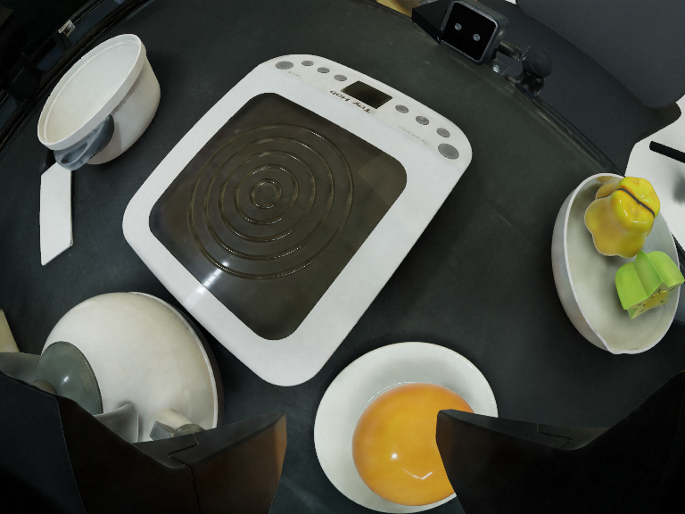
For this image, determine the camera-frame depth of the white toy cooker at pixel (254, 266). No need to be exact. approx. 0.15 m
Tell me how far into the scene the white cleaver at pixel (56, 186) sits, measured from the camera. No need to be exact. approx. 0.22 m
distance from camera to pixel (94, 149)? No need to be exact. approx. 0.18 m
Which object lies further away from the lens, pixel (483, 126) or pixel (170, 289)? pixel (483, 126)
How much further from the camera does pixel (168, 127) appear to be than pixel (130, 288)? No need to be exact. approx. 0.03 m
